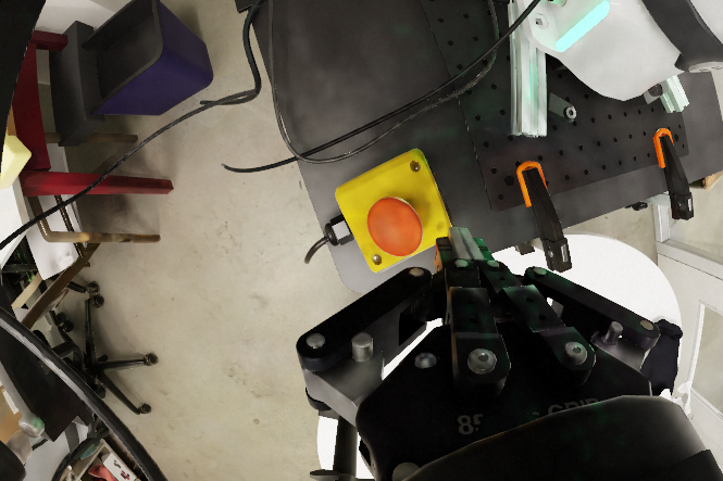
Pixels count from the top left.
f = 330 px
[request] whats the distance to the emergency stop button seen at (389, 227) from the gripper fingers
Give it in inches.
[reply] Approx. 1.9 inches.
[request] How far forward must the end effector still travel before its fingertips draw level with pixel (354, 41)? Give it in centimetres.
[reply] Approx. 16.9 centimetres.
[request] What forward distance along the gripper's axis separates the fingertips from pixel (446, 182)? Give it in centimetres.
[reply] Approx. 13.9 centimetres.
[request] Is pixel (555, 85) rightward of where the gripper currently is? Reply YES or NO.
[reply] YES.
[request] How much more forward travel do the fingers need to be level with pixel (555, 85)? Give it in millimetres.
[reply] Approx. 159 millimetres.
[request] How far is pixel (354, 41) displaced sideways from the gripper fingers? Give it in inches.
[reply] Left: 2.6 inches.
